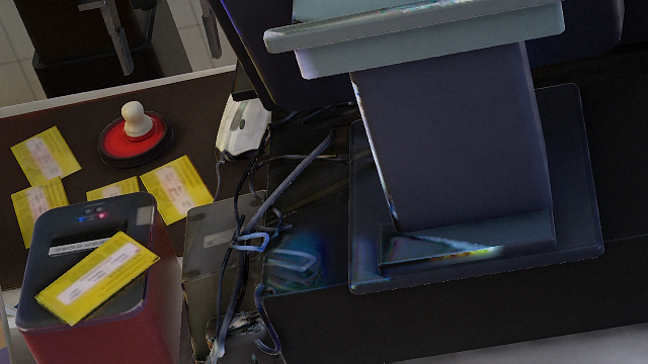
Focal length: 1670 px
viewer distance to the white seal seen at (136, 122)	1.73 m.
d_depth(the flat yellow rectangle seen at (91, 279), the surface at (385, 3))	0.22 m.
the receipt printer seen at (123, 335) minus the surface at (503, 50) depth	0.20 m.
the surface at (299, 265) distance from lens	1.40 m.
